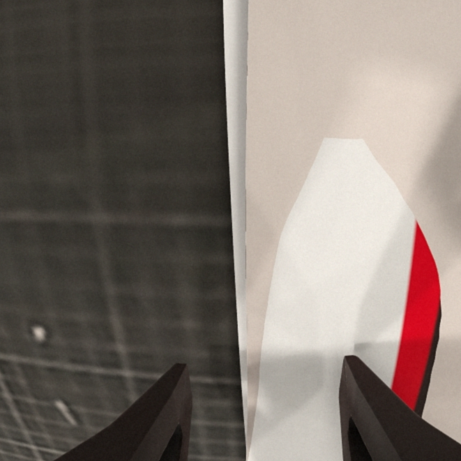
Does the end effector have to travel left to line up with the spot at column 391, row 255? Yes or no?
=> no
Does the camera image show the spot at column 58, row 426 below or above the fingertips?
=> below
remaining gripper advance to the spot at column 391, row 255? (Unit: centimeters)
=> 0.8
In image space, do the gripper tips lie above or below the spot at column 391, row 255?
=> below
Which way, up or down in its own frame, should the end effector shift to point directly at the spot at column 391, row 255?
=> up
